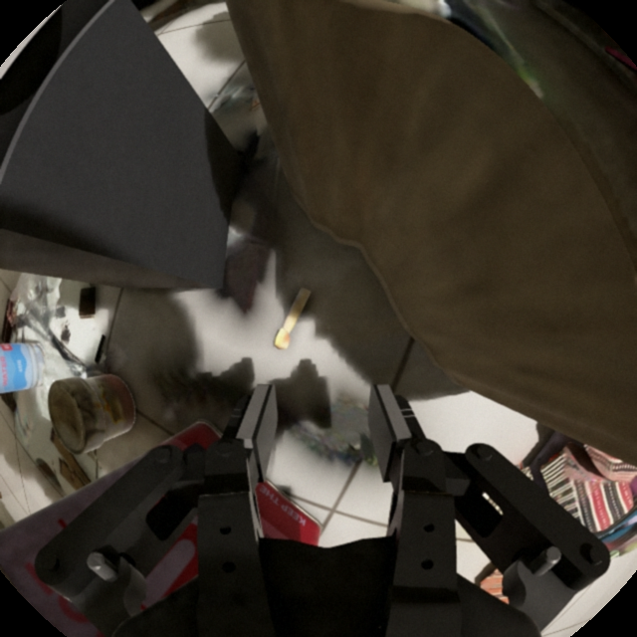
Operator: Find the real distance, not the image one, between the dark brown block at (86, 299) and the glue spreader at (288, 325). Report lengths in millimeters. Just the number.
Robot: 274
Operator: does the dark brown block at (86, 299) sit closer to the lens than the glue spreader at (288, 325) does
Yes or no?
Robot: No.
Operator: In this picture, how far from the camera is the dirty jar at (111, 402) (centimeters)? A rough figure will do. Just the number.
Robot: 22
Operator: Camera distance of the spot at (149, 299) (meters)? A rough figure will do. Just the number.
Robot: 0.26
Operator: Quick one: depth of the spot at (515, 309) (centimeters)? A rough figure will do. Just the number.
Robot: 7
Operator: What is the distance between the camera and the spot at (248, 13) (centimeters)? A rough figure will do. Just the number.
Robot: 5
